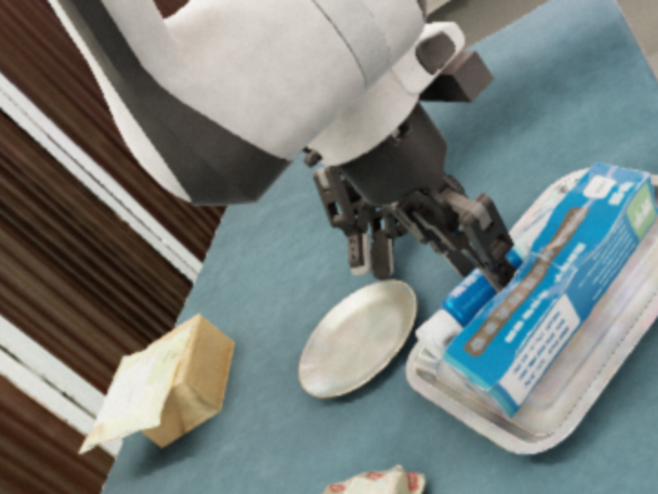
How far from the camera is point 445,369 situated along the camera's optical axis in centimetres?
58.3

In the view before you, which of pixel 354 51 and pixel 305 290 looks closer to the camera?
pixel 354 51

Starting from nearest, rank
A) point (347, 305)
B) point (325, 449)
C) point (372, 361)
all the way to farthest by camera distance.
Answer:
point (325, 449), point (372, 361), point (347, 305)

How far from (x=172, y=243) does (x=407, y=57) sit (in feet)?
3.08

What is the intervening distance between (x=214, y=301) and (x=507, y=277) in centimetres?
53.2

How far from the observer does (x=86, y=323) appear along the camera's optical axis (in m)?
1.03

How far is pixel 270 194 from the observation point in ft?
3.76

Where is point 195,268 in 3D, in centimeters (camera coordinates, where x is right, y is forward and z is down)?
(-24.6, 136.4, 3.9)

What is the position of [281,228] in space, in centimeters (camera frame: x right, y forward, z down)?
(-6.5, 101.7, -2.7)

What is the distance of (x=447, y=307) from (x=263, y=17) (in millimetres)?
299

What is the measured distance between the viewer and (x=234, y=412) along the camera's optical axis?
29.55 inches

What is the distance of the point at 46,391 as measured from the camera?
911mm

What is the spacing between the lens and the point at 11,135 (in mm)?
1179

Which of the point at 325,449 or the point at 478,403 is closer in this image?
the point at 478,403

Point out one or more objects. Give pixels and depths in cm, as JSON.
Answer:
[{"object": "plate", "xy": [356, 343], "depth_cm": 69.2}, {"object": "brown cardboard box", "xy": [215, 349], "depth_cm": 82.0}, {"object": "yellow snack bag", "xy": [132, 383], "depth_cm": 76.4}, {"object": "blue box", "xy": [578, 230], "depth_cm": 52.1}, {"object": "silver tray", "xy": [589, 372], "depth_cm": 48.5}]

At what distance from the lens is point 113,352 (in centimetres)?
104.5

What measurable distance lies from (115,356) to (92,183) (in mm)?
358

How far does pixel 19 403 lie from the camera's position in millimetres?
882
